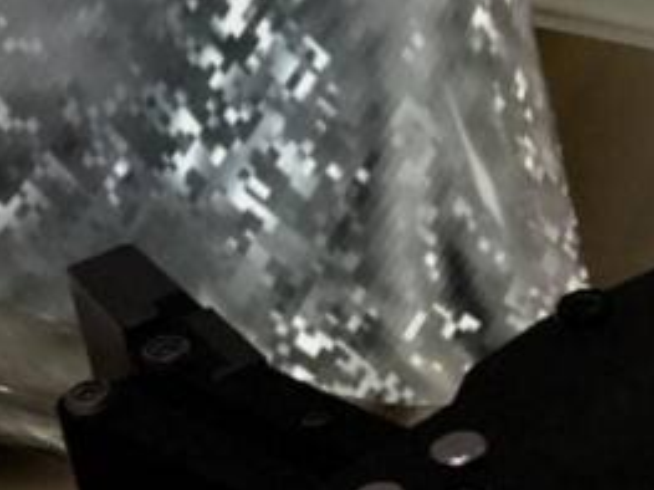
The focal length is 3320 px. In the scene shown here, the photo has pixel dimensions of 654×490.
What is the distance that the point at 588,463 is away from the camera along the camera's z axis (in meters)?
0.31

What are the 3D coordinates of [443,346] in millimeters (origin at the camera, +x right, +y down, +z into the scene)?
(14, 12, 386)

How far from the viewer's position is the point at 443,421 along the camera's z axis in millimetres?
320

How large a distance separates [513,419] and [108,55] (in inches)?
3.82

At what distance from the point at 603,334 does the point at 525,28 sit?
85 millimetres

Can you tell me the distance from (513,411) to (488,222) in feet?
0.23

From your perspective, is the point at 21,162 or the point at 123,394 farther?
the point at 21,162

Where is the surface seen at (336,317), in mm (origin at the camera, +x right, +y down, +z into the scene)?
(1, 9, 402)

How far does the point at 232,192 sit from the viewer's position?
0.41m

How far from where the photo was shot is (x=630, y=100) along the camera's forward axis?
49.3 cm

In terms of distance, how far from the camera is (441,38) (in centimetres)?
39.1

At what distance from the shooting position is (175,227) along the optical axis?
0.41 meters

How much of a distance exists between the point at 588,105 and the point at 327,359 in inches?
4.13

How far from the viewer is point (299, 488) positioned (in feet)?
1.04

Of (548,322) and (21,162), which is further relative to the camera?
(21,162)

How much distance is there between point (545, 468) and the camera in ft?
1.02

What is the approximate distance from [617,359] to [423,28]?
0.08m

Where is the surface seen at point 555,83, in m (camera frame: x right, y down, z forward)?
(0.034, -0.024, 0.497)

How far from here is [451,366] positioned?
1.260ft

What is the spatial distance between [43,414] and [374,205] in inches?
2.39
